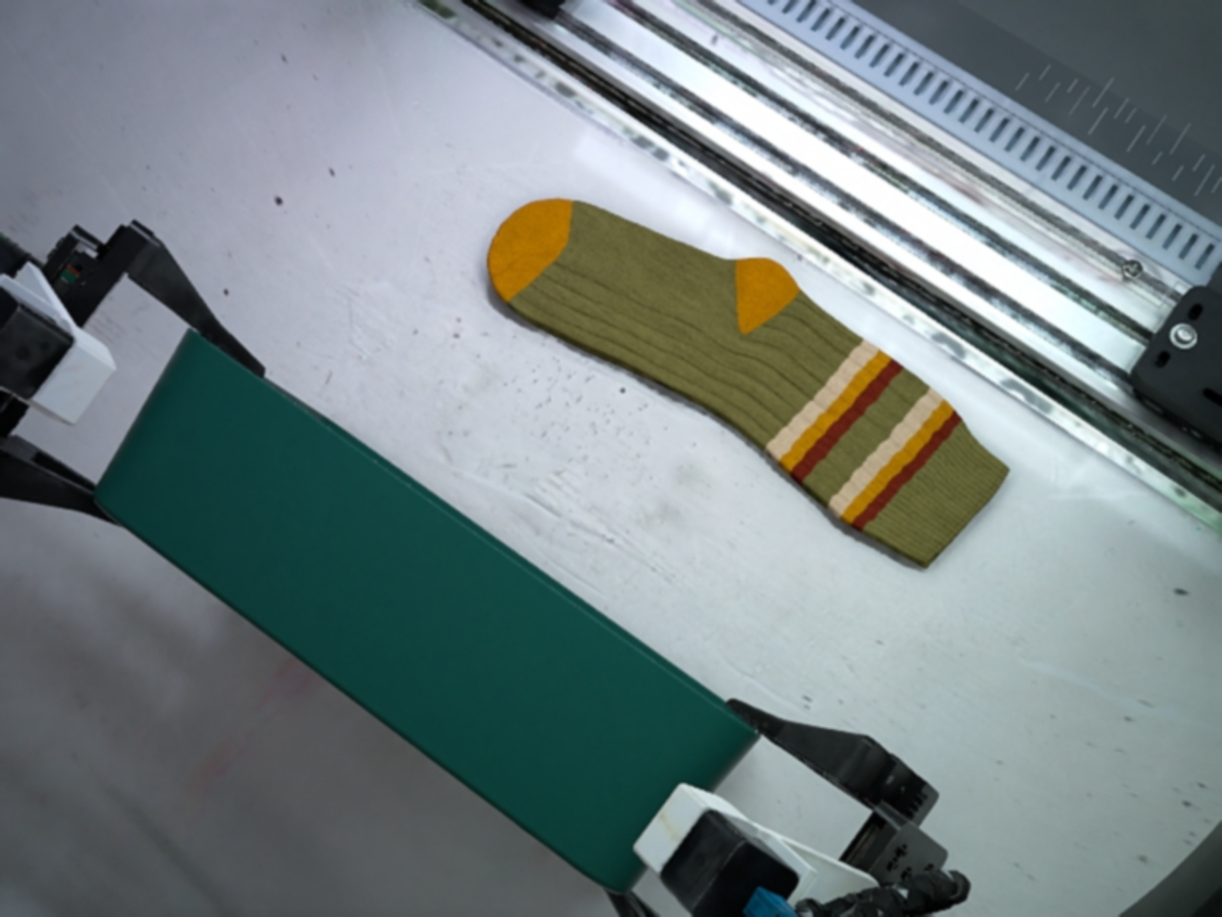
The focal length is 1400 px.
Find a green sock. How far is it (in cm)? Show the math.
Position in the image: (867, 406)
Edges: (521, 207), (986, 504)
Span in pixels = sqrt((986 - 521)**2 + (504 - 207)**2) = 552 px
Real span ~ 32.5 cm
Distance = focal length * real span / span in pixels = 1400 * 32.5 / 552 = 82.4 cm
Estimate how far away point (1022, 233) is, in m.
0.838
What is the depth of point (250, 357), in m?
0.638
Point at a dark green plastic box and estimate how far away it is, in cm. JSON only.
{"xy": [525, 710], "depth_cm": 56.0}
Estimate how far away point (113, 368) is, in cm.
53.9
